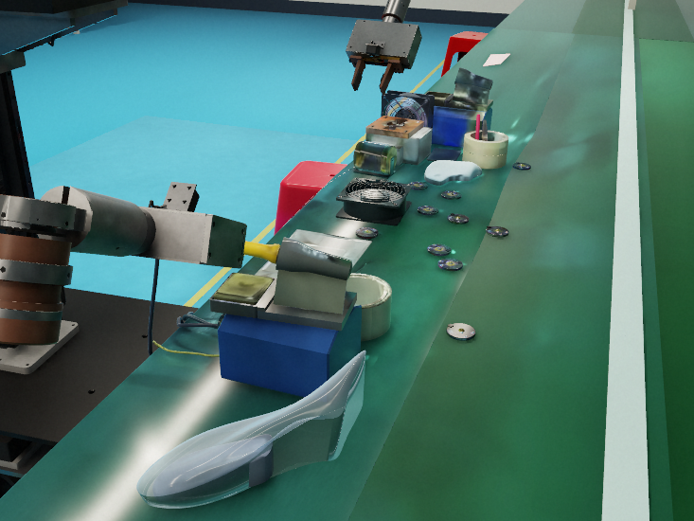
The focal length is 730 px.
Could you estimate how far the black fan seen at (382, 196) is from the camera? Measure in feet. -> 4.5 feet
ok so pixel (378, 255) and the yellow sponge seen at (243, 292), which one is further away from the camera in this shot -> Pixel (378, 255)
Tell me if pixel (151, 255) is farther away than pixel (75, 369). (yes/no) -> No
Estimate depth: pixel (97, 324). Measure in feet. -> 5.0 feet
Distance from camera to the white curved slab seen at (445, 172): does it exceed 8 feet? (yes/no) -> No
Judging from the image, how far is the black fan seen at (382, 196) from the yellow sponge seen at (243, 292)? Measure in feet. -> 1.8 feet
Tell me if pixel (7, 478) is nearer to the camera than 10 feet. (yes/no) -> Yes
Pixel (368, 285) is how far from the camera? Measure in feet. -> 3.4 feet
